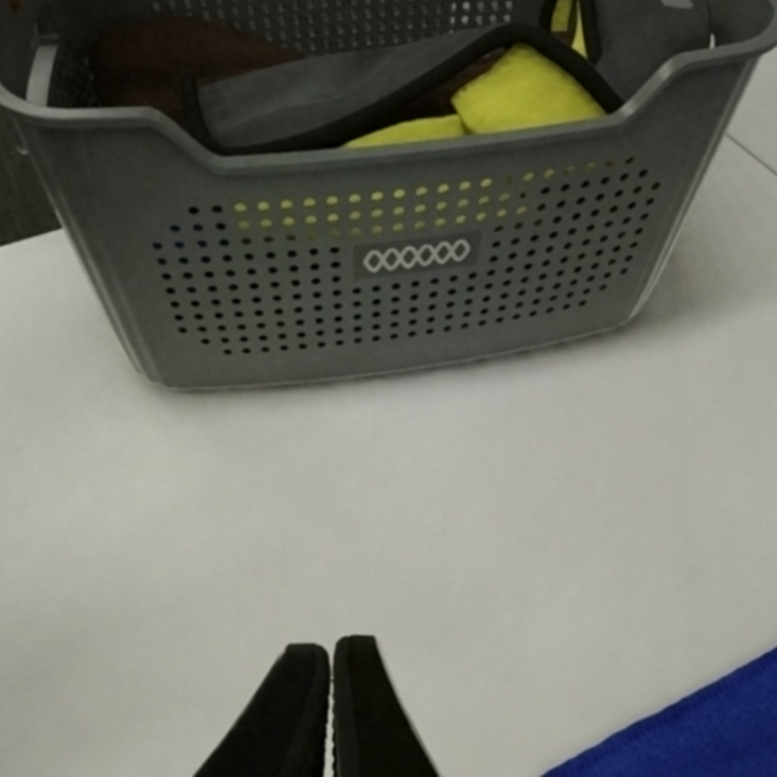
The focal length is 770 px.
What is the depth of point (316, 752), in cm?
9.5
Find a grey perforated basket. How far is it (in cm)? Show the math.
Location: (113, 208)
Edges: (38, 175), (706, 175)
Apparent span = 706 - 38 = 668 px
True span: about 31.5 cm
Distance = focal length * true span / apparent span = 770 * 31.5 / 668 = 36.3 cm
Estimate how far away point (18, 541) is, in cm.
40.0
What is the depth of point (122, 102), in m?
0.433
